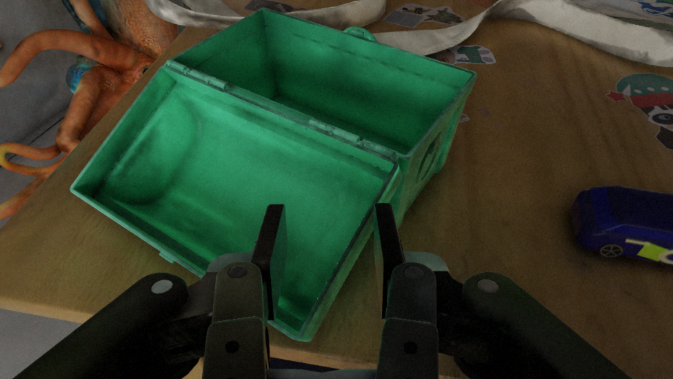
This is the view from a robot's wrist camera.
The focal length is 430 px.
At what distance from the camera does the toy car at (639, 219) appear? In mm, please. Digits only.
193
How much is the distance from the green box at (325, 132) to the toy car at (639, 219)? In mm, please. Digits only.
147
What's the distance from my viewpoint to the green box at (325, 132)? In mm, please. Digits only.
178
